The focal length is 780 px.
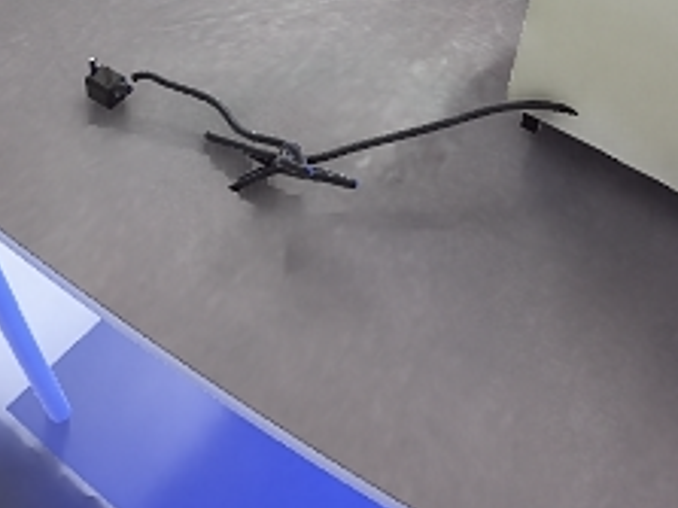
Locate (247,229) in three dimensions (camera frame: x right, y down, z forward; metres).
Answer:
(-0.063, -0.017, 0.542)

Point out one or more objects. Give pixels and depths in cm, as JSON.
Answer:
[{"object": "black power cord", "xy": [320, 174], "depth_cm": 50.8}]

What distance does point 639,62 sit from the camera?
0.488m

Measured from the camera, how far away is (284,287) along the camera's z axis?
51.4 centimetres

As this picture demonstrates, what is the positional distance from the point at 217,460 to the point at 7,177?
0.761 metres

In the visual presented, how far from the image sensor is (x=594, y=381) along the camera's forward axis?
478 mm

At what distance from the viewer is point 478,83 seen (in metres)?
0.650

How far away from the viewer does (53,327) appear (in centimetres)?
134.4

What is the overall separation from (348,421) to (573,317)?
168 mm

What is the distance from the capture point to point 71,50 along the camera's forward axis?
0.658 meters

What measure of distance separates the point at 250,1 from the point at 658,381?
49.4 cm

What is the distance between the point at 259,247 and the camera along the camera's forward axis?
1.748 feet

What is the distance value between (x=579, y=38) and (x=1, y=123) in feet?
1.495

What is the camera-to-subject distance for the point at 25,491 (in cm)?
115.2

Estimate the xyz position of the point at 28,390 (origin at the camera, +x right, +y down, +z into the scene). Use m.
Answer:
(-0.528, 0.243, 1.261)
